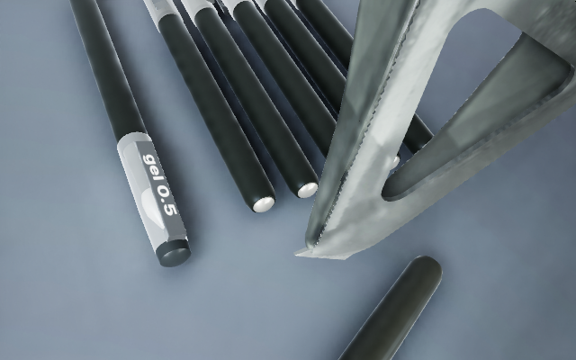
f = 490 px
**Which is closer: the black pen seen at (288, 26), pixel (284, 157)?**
pixel (284, 157)

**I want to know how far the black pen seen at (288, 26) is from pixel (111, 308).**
13.2cm

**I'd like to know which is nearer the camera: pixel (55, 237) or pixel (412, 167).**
pixel (412, 167)

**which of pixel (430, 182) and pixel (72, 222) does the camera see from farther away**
pixel (72, 222)

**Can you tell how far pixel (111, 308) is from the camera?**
13.6cm

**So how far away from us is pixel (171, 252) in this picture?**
13.7cm

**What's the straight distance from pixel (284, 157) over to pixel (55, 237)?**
7.4cm

